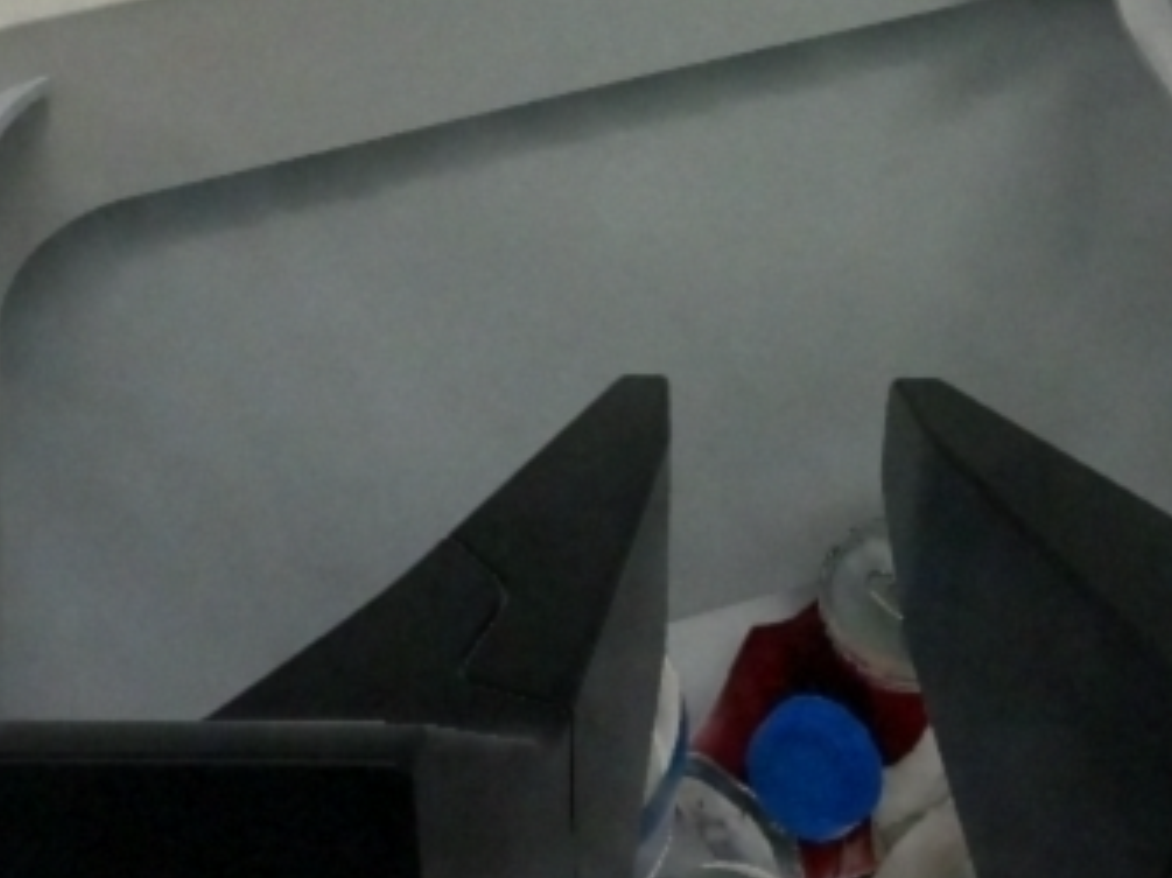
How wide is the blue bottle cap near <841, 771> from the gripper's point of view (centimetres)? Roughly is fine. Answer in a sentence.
To grasp the blue bottle cap near <841, 771>, the gripper must open about 4 cm.
